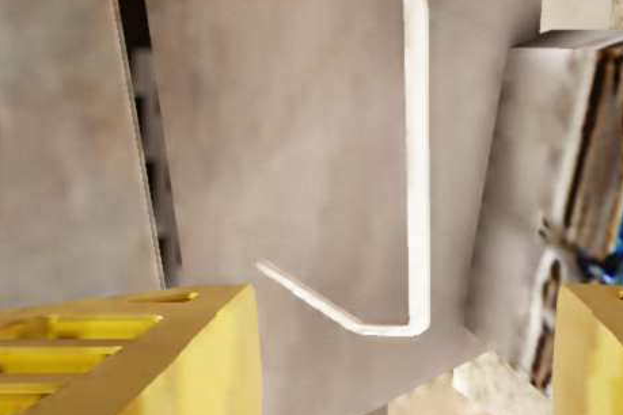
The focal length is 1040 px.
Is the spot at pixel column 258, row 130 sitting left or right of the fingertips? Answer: Left
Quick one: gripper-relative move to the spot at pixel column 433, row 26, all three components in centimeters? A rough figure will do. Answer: Right: 0 cm, then up: 1 cm, then forward: 9 cm
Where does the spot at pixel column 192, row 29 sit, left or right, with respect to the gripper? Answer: Left
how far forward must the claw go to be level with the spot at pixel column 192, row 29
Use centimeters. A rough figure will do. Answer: 6 cm
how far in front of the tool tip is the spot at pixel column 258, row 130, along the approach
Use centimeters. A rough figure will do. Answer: 7 cm
